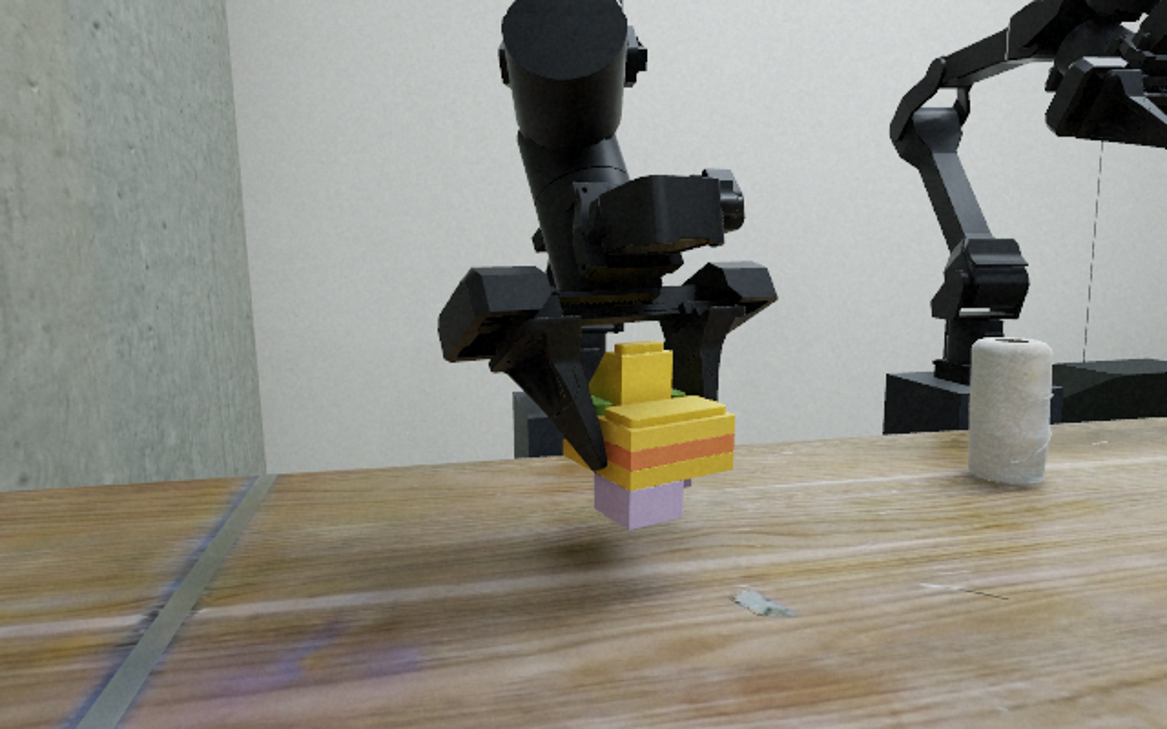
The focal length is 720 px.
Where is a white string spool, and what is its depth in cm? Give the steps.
Pixel: (1007, 401)
Opposite edges: (1010, 337), (1010, 484)
Span in pixels = 484 - 337 = 147 px
Real span ≈ 10.6 cm
Distance from the camera = focal length * real span / span in pixels = 720 * 10.6 / 147 = 51.9 cm
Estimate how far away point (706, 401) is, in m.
0.367
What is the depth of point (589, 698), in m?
0.268
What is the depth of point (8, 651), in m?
0.304
